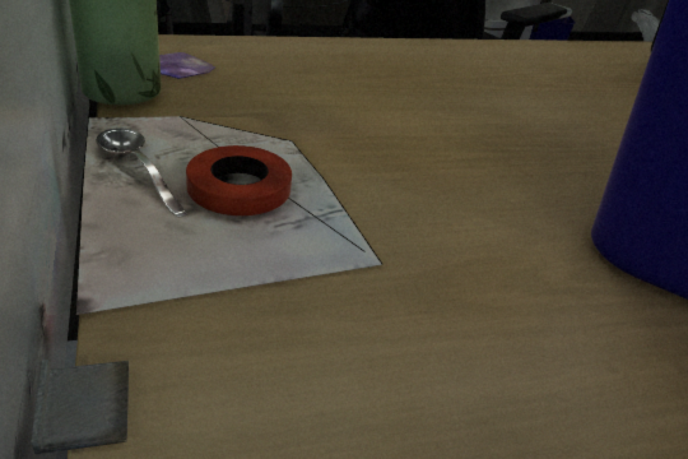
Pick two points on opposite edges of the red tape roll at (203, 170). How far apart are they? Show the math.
True size ≈ 8.9 cm
Edge pixels: (186, 180), (291, 180)
Size in pixels = 291 - 186 = 105 px
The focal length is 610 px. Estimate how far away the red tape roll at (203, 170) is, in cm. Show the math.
Distance from the camera = focal length · true size / size in pixels = 610 · 8.9 / 105 = 51.7 cm
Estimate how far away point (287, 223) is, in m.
0.501
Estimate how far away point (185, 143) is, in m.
0.596
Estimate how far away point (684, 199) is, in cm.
43.3
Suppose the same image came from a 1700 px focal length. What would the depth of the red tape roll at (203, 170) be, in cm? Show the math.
Distance from the camera = focal length · true size / size in pixels = 1700 · 8.9 / 105 = 144.1 cm
